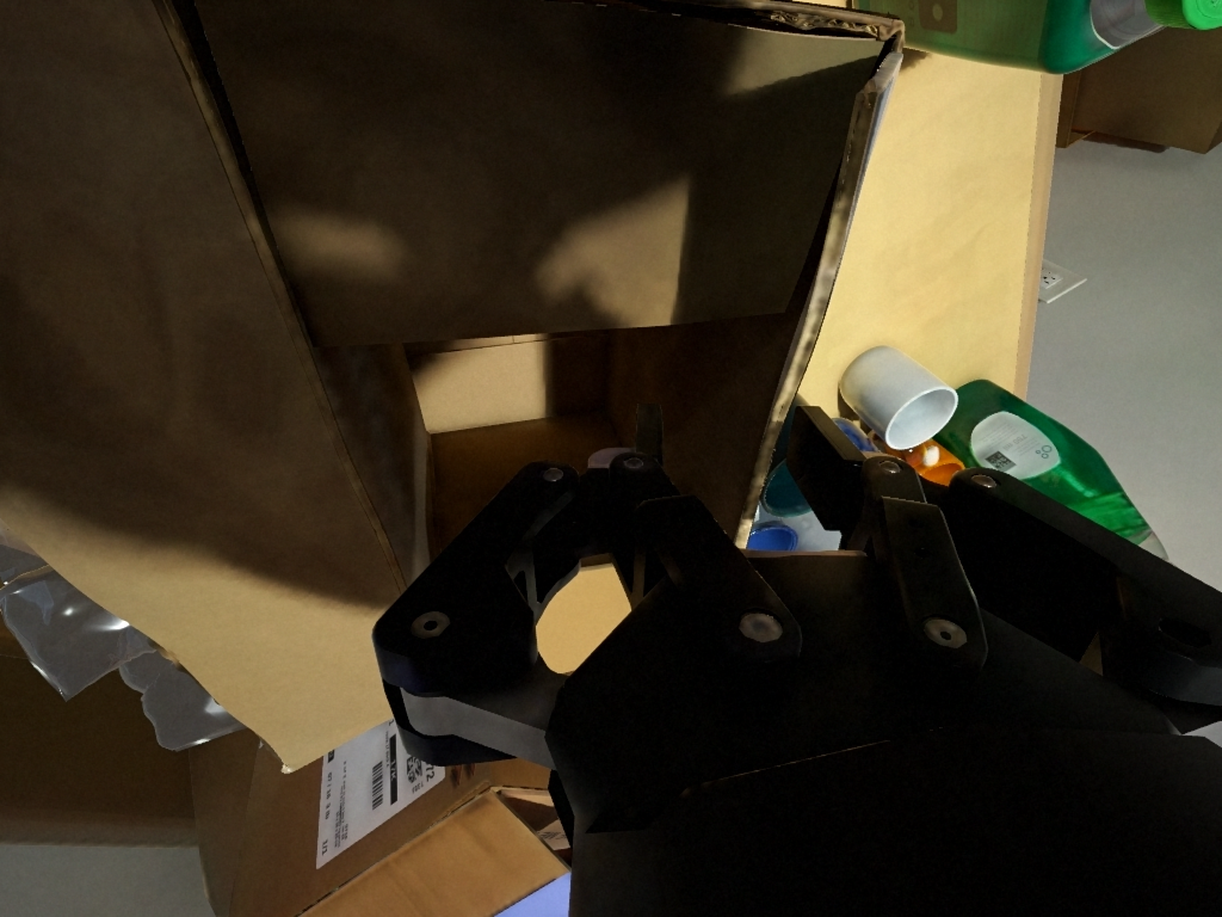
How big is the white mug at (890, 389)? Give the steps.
Physical size ≈ 11.0 cm
Endpoints: (856, 357), (936, 432)
Size in the image = √((936 − 856)² + (432 − 357)²) = 110 px
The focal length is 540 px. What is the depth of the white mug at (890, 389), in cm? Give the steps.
Depth = focal length × physical size / size in the image = 540 × 11.0 / 110 = 54.0 cm
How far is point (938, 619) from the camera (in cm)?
7.7
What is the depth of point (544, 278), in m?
0.158
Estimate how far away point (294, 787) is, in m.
0.486
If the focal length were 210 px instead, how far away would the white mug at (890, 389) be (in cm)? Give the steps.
Depth = focal length × physical size / size in the image = 210 × 11.0 / 110 = 21.0 cm
